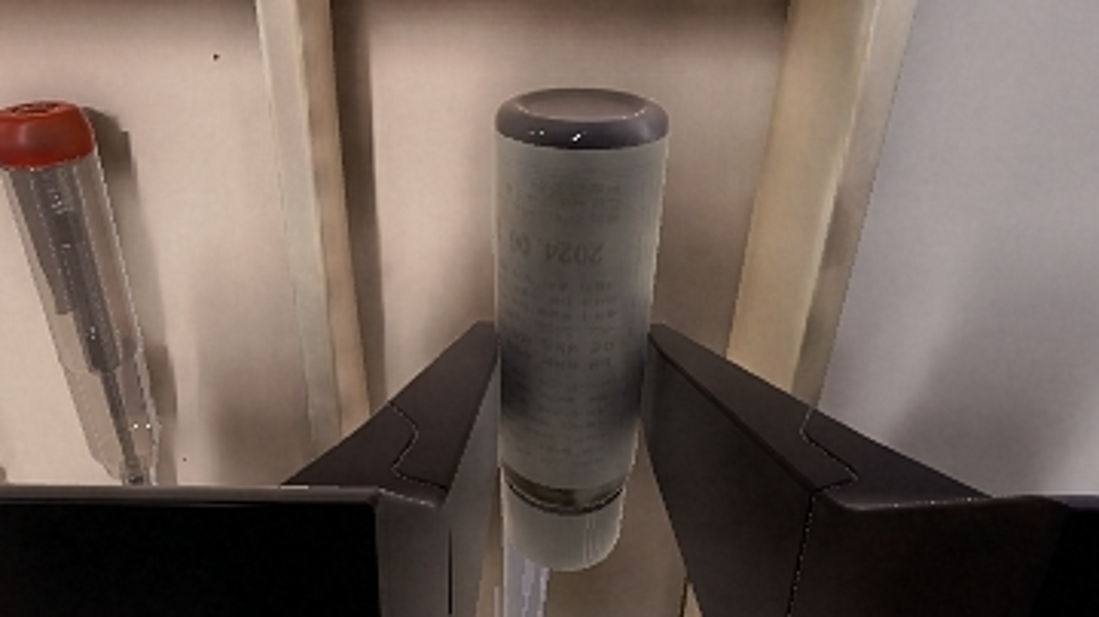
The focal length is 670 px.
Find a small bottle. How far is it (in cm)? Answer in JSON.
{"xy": [575, 435], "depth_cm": 9.9}
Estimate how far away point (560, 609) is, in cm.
17.6
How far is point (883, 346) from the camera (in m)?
0.146
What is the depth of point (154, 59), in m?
0.118
